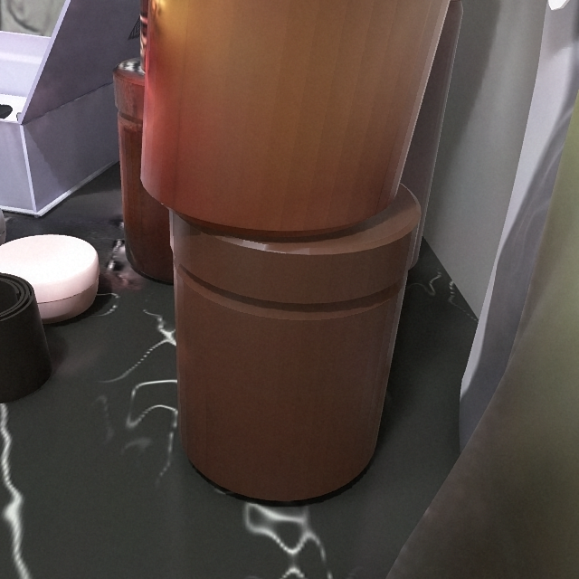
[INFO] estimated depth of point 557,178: 9.9 centimetres
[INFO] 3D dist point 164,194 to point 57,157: 26.3 centimetres
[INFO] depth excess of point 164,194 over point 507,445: 10.4 centimetres
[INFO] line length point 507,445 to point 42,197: 37.8 centimetres
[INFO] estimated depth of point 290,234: 16.9 centimetres
